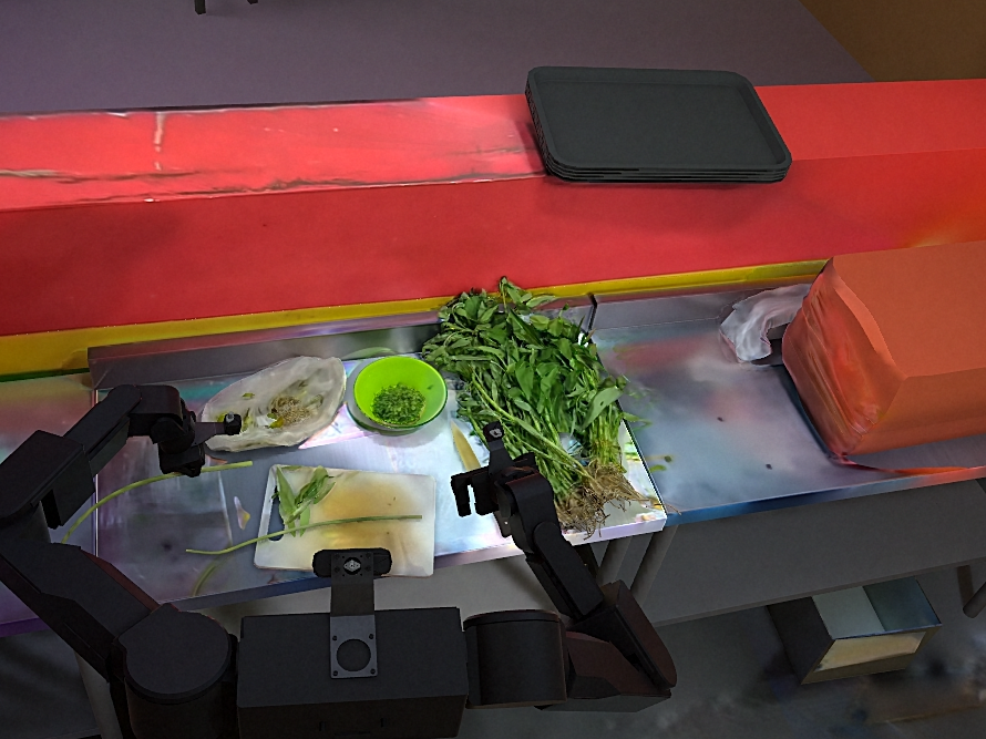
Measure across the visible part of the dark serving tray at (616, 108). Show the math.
Physical size ≈ 47.7 cm
Edges: (538, 116), (771, 120)
Apparent size = √((771 − 538)² + (120 − 116)²) = 233 px
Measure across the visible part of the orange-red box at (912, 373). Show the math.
Physical size ≈ 39.0 cm
Edges: (900, 248), (920, 444)
Apparent size = √((920 − 900)² + (444 − 248)²) = 197 px
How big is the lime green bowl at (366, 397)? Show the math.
Physical size ≈ 18.2 cm
Edges: (353, 392), (447, 392)
Apparent size = 447 − 353 = 94 px
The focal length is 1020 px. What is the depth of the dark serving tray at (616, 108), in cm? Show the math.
Depth = focal length × physical size ÷ apparent size = 1020 × 47.7 ÷ 233 = 208.8 cm
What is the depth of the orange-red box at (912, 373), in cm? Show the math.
Depth = focal length × physical size ÷ apparent size = 1020 × 39.0 ÷ 197 = 201.9 cm
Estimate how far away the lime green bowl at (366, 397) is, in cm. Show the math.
Depth = focal length × physical size ÷ apparent size = 1020 × 18.2 ÷ 94 = 197.5 cm
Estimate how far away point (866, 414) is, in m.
1.914
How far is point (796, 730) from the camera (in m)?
2.516
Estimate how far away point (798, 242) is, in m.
2.246
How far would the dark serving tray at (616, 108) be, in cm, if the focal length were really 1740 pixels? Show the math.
Depth = focal length × physical size ÷ apparent size = 1740 × 47.7 ÷ 233 = 356.2 cm
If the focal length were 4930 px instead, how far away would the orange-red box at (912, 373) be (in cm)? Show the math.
Depth = focal length × physical size ÷ apparent size = 4930 × 39.0 ÷ 197 = 976.0 cm
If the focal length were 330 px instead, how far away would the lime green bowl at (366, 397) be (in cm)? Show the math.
Depth = focal length × physical size ÷ apparent size = 330 × 18.2 ÷ 94 = 63.9 cm
